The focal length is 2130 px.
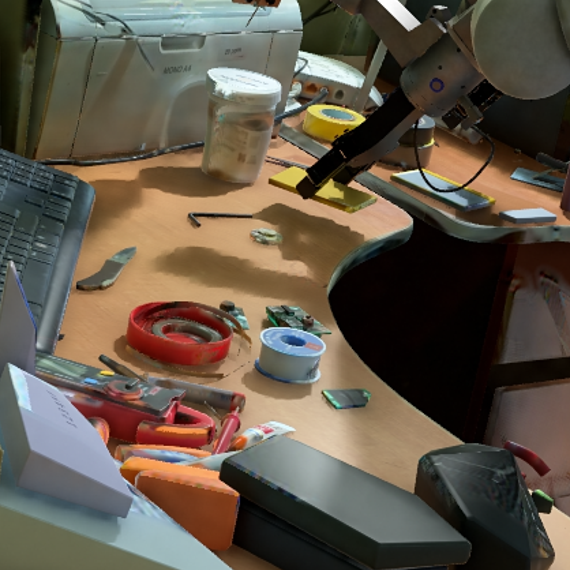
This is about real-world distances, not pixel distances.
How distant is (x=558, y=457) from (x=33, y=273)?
822 millimetres

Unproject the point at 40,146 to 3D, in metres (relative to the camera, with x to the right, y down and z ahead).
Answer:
(-0.240, -0.136, 2.092)

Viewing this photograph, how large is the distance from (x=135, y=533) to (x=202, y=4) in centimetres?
97.1

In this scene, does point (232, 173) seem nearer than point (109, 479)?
No

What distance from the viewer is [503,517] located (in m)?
1.43

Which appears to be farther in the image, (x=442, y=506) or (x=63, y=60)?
(x=63, y=60)

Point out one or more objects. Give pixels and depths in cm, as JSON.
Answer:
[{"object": "pale lavender box", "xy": [77, 453], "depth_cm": 134.0}, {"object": "dark angular box", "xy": [396, 522], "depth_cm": 138.9}]

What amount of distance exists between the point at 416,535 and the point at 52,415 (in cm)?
24.8

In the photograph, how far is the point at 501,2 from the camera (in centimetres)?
159.8

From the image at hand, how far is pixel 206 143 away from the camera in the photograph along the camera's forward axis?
2.16 meters

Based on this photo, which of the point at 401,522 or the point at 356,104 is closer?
the point at 401,522

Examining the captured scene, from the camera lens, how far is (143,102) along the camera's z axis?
2.16 metres

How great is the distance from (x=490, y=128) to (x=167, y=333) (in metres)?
0.82

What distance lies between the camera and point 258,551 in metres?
1.41

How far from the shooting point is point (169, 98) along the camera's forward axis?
7.158 ft

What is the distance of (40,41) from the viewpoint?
206.5 centimetres

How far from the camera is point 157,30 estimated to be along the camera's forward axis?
2.13 metres

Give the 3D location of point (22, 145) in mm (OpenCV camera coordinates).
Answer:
(-257, -137, 2092)
